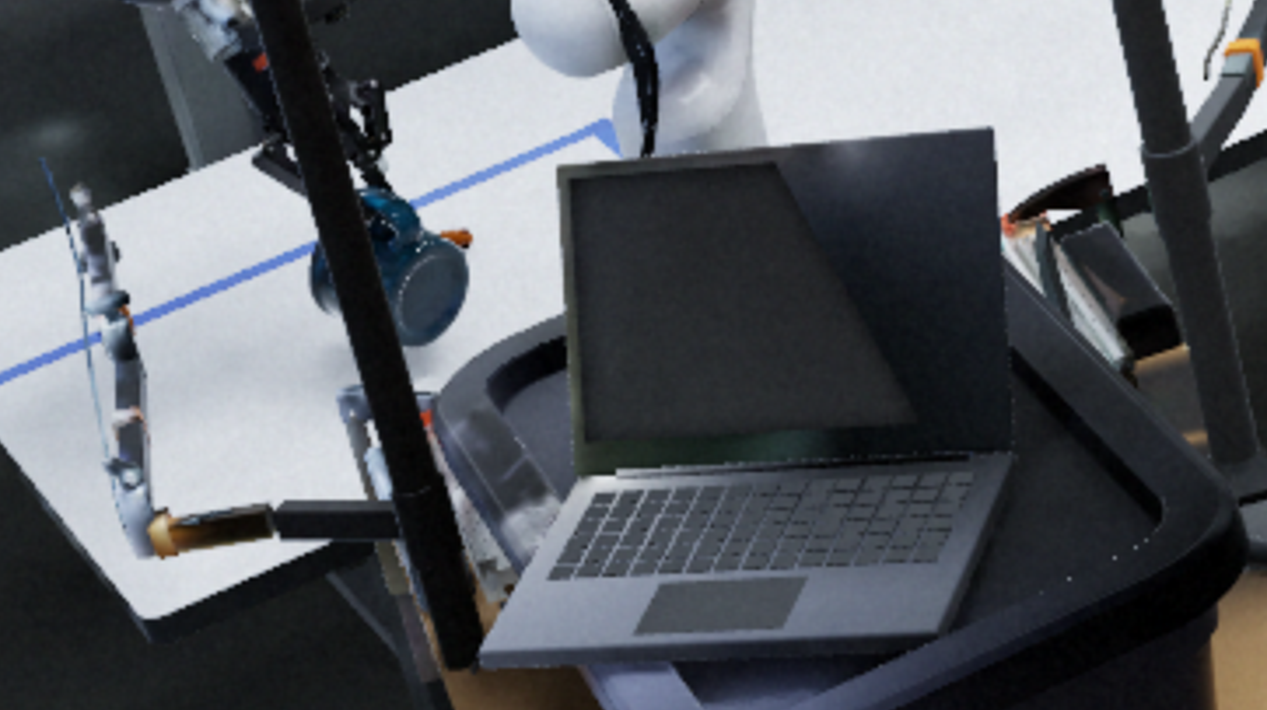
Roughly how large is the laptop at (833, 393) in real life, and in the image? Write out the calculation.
True span ≈ 30.4 cm
Edge pixels: (571, 404), (1010, 386)
Span in pixels = √((1010 - 571)² + (404 - 386)²) = 439 px
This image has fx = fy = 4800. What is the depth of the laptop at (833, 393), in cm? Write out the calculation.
Depth = focal length × true span / span in pixels = 4800 × 30.4 / 439 = 332.4 cm
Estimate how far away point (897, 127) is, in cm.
421.6
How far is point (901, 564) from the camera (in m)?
2.988
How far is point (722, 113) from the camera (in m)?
3.562
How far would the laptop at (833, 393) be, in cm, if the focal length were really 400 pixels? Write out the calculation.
Depth = focal length × true span / span in pixels = 400 × 30.4 / 439 = 27.7 cm
